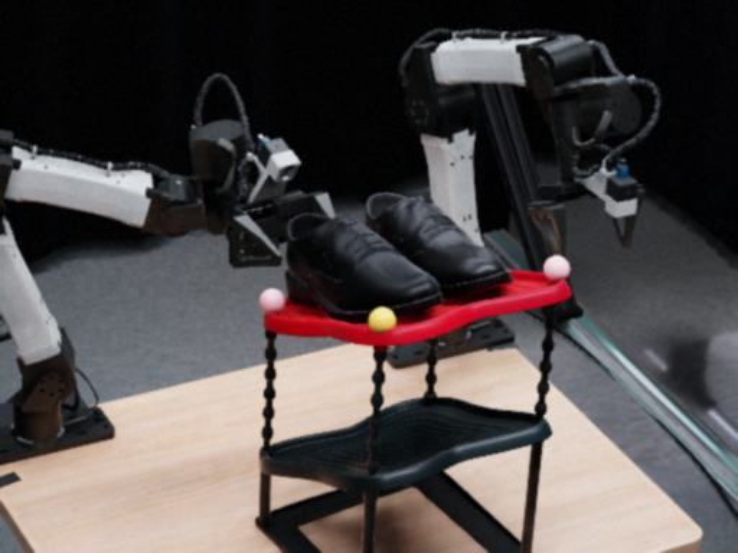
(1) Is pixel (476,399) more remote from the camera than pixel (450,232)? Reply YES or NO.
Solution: YES
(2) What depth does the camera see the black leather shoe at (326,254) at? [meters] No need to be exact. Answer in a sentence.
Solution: The camera sees the black leather shoe at (326,254) at a depth of 2.9 m.
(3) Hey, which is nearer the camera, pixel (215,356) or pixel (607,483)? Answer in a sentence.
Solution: Checking pixel (215,356) against pixel (607,483), the one with less depth is pixel (607,483).
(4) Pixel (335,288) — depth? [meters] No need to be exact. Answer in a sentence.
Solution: Looking through the camera, pixel (335,288) is about 2.9 m away.
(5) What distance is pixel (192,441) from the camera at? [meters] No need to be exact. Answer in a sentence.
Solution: The distance between the camera and pixel (192,441) comes out to 3.3 m.
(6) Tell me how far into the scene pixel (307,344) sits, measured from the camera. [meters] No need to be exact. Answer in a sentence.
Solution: Pixel (307,344) lies at roughly 4.8 m from the camera.
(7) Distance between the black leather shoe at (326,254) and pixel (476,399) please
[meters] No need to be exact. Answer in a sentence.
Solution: Pixel (476,399) lies at a distance from the black leather shoe at (326,254) of about 0.6 m.
